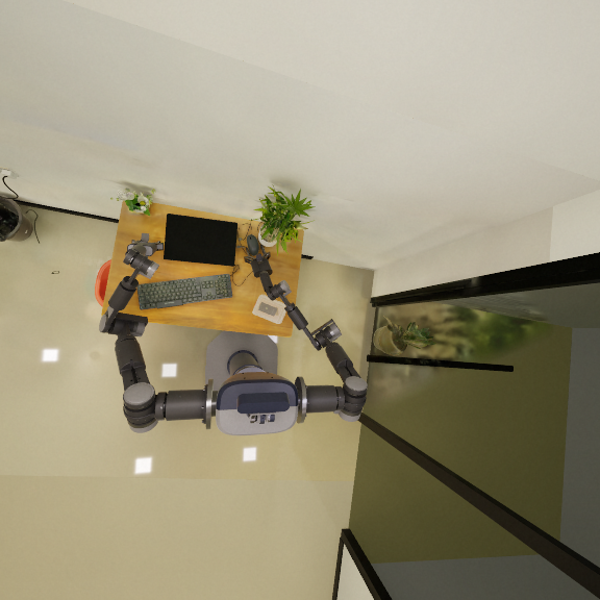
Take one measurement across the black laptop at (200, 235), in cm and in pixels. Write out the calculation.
Real size ≈ 22.4 cm
Opposite edges: (198, 262), (202, 217)
Size in the image = √((202 - 198)² + (262 - 217)²) = 45 px
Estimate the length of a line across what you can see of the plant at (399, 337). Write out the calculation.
Real size ≈ 46.0 cm
Opposite edges: (374, 333), (432, 344)
Size in the image = √((432 - 374)² + (344 - 333)²) = 59 px
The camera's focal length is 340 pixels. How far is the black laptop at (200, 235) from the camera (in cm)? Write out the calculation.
Depth = focal length × real size / size in the image = 340 × 22.4 / 45 = 169.2 cm
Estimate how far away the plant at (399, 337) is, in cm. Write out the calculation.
Depth = focal length × real size / size in the image = 340 × 46.0 / 59 = 265.1 cm
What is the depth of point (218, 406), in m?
1.145
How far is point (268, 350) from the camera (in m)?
2.471
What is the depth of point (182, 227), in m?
1.684
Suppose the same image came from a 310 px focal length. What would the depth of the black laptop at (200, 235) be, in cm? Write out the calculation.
Depth = focal length × real size / size in the image = 310 × 22.4 / 45 = 154.3 cm
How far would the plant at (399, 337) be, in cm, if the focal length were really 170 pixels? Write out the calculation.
Depth = focal length × real size / size in the image = 170 × 46.0 / 59 = 132.5 cm
